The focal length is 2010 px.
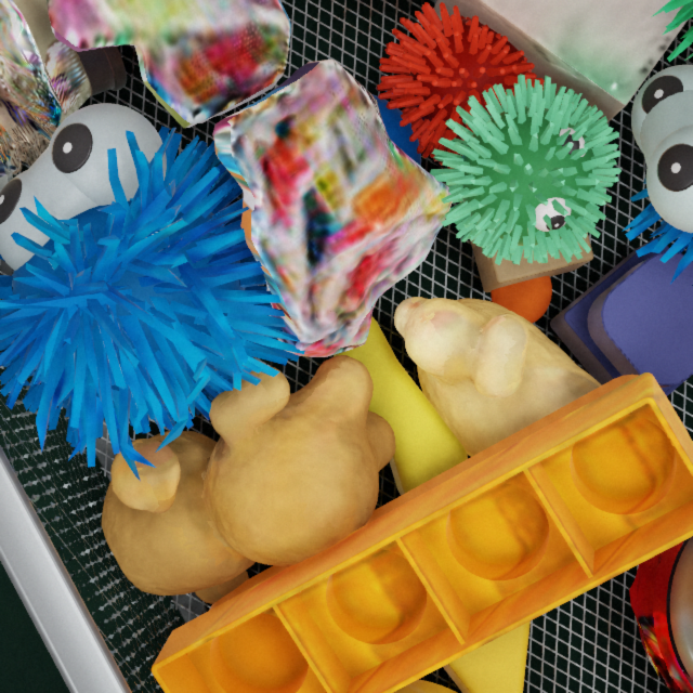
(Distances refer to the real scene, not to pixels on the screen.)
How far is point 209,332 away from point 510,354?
0.227 ft

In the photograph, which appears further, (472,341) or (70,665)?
(472,341)

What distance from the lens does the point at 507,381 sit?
453mm

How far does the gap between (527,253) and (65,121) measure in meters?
0.10

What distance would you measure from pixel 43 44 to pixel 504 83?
0.10 meters

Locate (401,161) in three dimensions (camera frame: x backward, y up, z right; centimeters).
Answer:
(-44.1, 4.1, 1.2)

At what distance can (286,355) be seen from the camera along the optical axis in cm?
44.3

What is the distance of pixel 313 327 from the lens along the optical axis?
0.43m

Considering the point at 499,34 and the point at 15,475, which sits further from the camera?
the point at 499,34

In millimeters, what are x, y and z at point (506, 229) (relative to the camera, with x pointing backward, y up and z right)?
(-436, 26, 35)

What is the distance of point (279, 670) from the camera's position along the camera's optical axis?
468 millimetres

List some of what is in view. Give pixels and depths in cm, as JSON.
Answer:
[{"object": "colourful crumpled wrapper", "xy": [302, 155], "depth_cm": 42.2}, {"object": "blue spiky ball", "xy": [114, 271], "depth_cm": 41.9}, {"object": "small green ball", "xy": [510, 198], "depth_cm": 43.9}, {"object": "grey mesh bin", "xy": [66, 626], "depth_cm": 41.1}]

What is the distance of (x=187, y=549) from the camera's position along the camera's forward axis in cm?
44.9

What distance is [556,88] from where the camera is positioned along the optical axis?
1.561 feet

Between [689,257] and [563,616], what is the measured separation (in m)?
0.10

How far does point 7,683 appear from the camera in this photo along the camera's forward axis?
48.3 centimetres

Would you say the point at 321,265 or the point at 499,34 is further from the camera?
the point at 499,34

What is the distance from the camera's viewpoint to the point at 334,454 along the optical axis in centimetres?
44.1
